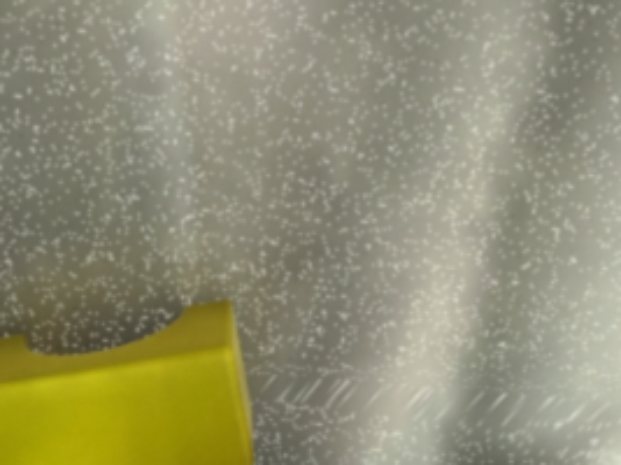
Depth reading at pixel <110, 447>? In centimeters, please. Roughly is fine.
17
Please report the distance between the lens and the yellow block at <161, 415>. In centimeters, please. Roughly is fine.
17
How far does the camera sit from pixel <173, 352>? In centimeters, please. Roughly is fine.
17
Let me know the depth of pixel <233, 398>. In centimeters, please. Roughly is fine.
17
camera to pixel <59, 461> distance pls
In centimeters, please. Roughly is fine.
17
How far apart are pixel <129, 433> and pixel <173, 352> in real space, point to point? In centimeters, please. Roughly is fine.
2
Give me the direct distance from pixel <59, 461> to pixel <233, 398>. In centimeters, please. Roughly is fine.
4
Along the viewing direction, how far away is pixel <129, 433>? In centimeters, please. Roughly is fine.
17
